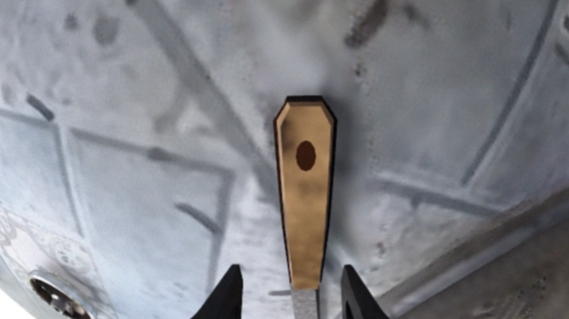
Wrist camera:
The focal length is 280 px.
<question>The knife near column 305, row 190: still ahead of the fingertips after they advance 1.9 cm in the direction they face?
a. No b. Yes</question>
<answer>a</answer>
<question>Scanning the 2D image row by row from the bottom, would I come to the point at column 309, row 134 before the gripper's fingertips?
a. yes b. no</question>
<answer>b</answer>
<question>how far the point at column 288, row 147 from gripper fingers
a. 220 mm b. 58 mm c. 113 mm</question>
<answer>b</answer>
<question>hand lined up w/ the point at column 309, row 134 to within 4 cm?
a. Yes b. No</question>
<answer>b</answer>
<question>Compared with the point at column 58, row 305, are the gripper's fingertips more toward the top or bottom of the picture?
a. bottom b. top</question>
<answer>b</answer>
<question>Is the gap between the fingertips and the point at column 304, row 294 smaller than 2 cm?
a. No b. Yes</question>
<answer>a</answer>
